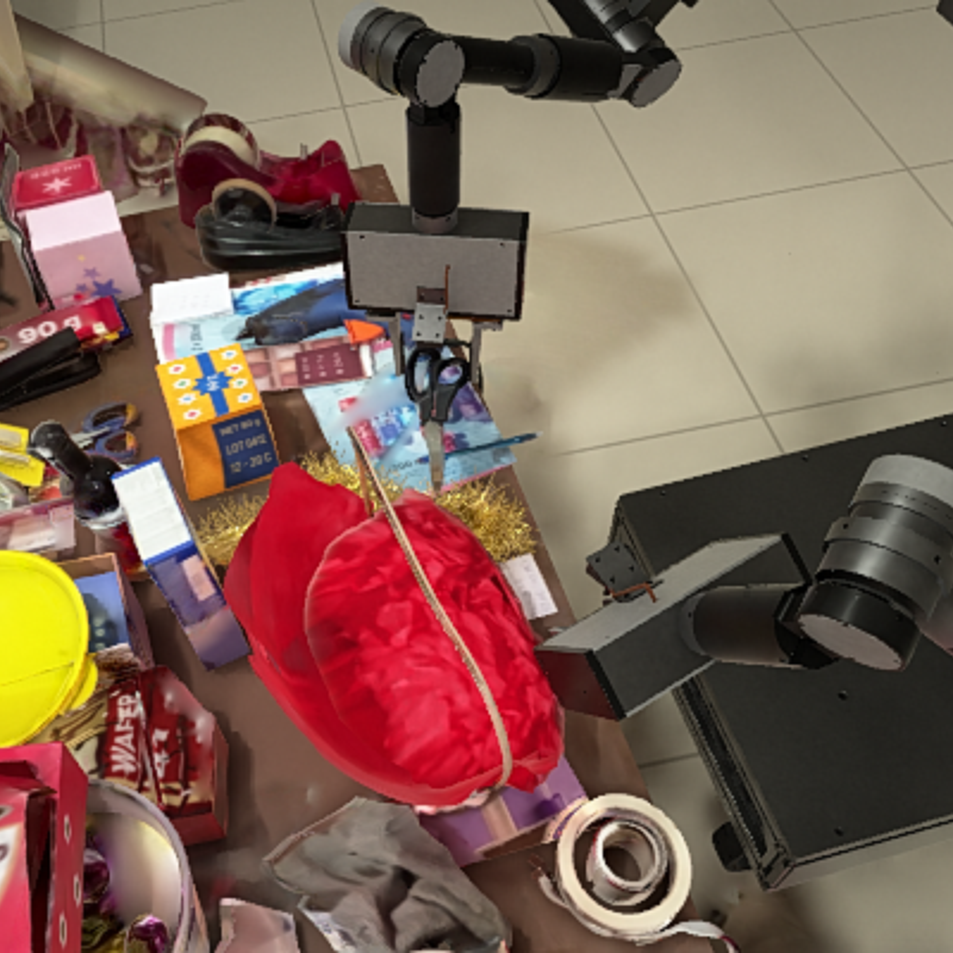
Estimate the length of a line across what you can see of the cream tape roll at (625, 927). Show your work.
Real size ≈ 9.1 cm
Opposite edges: (602, 934), (688, 853)
Size in the image = sqrt((688 - 602)^2 + (934 - 853)^2) = 118 px
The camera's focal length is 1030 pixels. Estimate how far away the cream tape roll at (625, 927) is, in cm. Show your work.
Depth = focal length * real size / size in the image = 1030 * 9.1 / 118 = 79.4 cm
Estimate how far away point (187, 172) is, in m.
1.259
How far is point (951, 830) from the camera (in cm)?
117.7
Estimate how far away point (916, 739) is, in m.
1.175
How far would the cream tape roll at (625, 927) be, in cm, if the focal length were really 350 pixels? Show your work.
Depth = focal length * real size / size in the image = 350 * 9.1 / 118 = 27.0 cm
